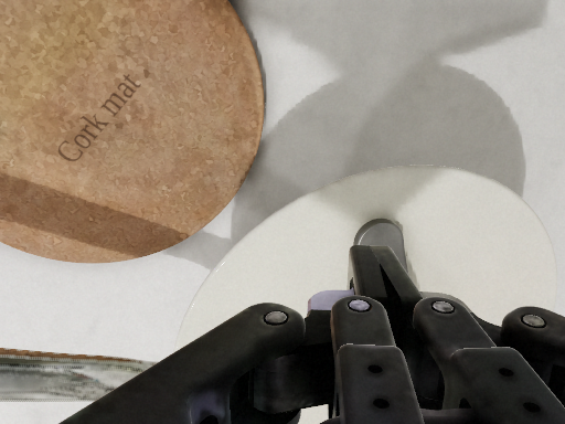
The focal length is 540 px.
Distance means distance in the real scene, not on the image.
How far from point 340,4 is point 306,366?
237 mm

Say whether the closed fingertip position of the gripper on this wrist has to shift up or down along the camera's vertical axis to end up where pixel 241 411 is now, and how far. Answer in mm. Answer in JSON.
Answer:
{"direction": "down", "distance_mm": 25}

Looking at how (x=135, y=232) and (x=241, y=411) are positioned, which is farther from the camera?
(x=135, y=232)

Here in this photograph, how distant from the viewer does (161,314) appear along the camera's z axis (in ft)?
1.20

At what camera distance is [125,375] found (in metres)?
0.24

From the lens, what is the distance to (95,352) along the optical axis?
1.201ft

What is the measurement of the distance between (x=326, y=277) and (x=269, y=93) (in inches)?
4.95

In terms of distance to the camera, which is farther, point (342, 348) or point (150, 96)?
point (150, 96)

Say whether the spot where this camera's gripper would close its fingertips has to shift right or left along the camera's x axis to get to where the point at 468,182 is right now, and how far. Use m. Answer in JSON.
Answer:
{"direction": "right", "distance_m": 0.054}

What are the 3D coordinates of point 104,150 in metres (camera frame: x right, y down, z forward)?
(-0.097, -0.033, 0.294)

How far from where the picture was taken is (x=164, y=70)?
28.3cm

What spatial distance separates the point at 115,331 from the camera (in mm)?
362

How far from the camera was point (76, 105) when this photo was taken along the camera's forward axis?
28.0 cm

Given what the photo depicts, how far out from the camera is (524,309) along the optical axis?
4.78 inches

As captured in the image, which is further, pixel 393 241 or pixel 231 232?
pixel 231 232

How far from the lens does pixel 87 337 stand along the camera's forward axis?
1.177 feet

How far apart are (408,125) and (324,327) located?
247 millimetres

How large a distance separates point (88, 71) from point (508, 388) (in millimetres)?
249

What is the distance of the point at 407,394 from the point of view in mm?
86

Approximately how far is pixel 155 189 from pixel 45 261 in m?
0.08

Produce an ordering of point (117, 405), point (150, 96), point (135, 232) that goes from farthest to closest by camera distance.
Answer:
point (135, 232) → point (150, 96) → point (117, 405)

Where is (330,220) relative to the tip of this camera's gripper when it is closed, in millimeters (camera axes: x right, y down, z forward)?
(-6, -16, 56)

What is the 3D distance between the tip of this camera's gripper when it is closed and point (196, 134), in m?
0.17

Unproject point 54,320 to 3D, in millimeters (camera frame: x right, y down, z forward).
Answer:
(-145, 69, 346)

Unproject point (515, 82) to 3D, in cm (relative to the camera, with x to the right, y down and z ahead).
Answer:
(15.1, -8.4, 35.2)

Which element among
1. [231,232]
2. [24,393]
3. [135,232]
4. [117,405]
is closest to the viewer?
[117,405]
